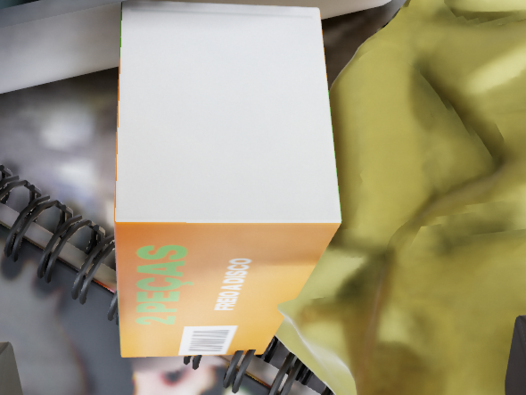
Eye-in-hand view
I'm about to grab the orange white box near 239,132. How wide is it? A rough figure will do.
4 cm.
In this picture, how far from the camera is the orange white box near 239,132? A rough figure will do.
16 cm.
